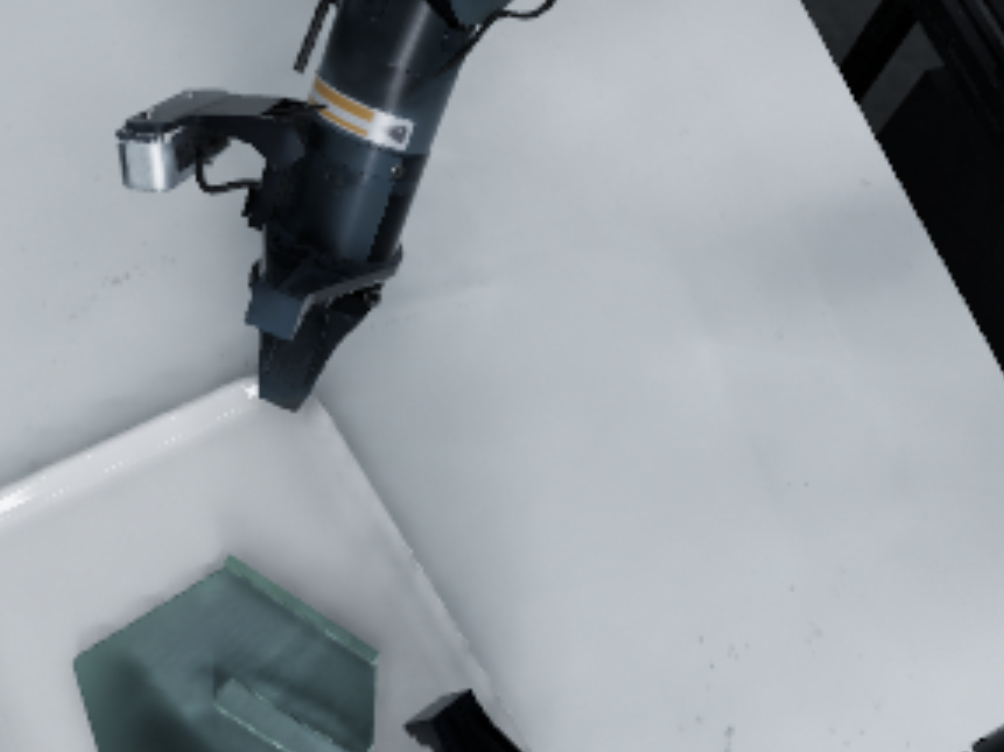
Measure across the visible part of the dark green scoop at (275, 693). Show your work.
True size ≈ 12.6 cm
Edge pixels: (94, 644), (373, 721)
Apparent size = √((373 − 94)² + (721 − 644)²) = 289 px
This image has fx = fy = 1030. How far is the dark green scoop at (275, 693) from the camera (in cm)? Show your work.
Distance from the camera = focal length × true size / apparent size = 1030 × 12.6 / 289 = 44.9 cm
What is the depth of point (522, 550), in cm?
51.5
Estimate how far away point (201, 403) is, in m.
0.501
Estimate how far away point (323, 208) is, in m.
0.444
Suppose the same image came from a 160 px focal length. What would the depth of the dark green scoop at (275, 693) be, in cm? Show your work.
Distance from the camera = focal length × true size / apparent size = 160 × 12.6 / 289 = 7.0 cm
